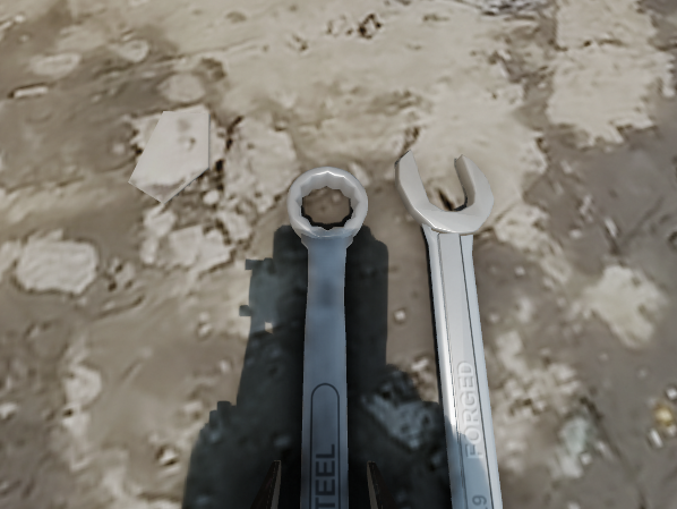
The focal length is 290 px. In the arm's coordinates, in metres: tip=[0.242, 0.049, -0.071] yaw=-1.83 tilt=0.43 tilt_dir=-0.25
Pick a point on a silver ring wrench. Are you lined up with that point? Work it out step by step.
Silver ring wrench: at (324, 363)
Spot straight below the gripper: (323, 459)
Gap right in the image ≈ 0.000 m
Gap up in the image ≈ 0.033 m
Image right, in the arm's axes = (cos(yaw), sin(yaw)) = (cos(-1.83), sin(-1.83)) = (-0.256, -0.967)
Image up, in the arm's axes = (-sin(yaw), cos(yaw)) = (0.967, -0.256)
Move = gap right * image right + gap up * image up = 0.000 * (-0.256, -0.967) + 0.033 * (0.967, -0.256) = (0.032, -0.008) m
Goal = tip + move = (0.242, 0.049) + (0.032, -0.008) = (0.274, 0.041) m
Length of the move = sqrt(0.032^2 + (-0.008)^2) = 0.033 m
Lined up (within 0.02 m)? 0.033 >= 0.02, so no
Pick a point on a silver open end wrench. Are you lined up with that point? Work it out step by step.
Silver open end wrench: at (452, 323)
Spot straight below the gripper: (323, 459)
Gap right in the image ≈ 0.049 m
Gap up in the image ≈ 0.047 m
Image right, in the arm's axes = (cos(yaw), sin(yaw)) = (cos(-1.83), sin(-1.83)) = (-0.256, -0.967)
Image up, in the arm's axes = (-sin(yaw), cos(yaw)) = (0.967, -0.256)
Move = gap right * image right + gap up * image up = 0.049 * (-0.256, -0.967) + 0.047 * (0.967, -0.256) = (0.033, -0.059) m
Goal = tip + move = (0.242, 0.049) + (0.033, -0.059) = (0.275, -0.010) m
Length of the move = sqrt(0.033^2 + (-0.059)^2) = 0.068 m
Lined up (within 0.02 m)? 0.068 >= 0.02, so no
